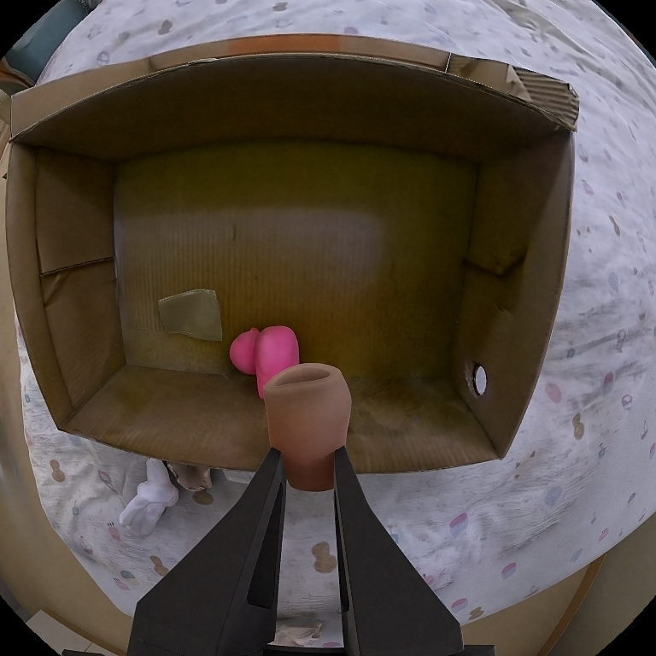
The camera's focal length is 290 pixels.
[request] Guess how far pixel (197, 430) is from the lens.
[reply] ~15.2 cm
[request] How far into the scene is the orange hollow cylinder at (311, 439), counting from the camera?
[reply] ~8.7 cm
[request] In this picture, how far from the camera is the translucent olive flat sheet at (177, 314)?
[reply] ~18.9 cm
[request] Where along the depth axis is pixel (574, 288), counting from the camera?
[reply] ~21.4 cm
